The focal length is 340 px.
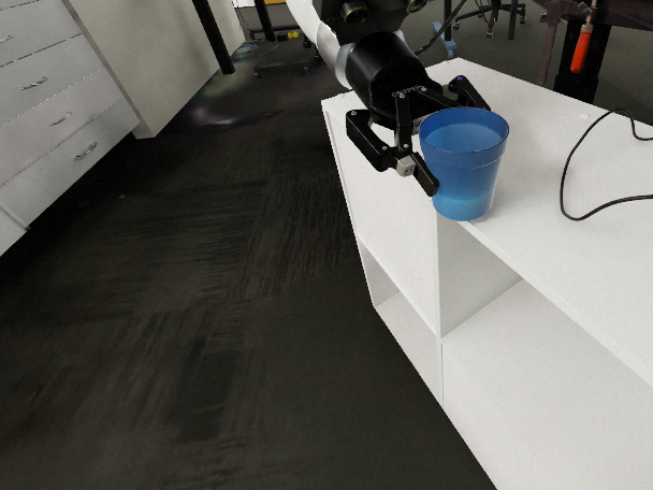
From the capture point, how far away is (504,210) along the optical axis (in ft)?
0.96

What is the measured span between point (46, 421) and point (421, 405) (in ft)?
2.79

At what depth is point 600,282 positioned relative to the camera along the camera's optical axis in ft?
0.72

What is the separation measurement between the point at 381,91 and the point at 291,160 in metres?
1.32

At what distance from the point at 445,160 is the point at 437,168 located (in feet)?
0.05

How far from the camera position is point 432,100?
11.59 inches

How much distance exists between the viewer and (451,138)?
0.29 metres

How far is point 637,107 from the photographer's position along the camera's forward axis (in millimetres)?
1257

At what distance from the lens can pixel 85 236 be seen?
151.9cm

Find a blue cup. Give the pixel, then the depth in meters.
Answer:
(474, 157), 0.227 meters

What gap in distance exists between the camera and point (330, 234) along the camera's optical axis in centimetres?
120.8

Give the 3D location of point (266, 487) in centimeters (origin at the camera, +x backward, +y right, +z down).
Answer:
(-79.3, -8.6, 44.7)

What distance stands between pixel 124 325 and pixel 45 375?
17.4 cm

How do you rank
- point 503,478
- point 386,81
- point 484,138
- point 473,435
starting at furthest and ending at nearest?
point 473,435 → point 503,478 → point 386,81 → point 484,138

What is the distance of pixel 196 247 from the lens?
1.33 metres

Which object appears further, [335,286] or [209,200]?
[209,200]

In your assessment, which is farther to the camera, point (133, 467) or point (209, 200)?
point (209, 200)

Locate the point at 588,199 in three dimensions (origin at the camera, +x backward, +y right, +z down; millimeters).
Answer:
(-272, 253, -43)
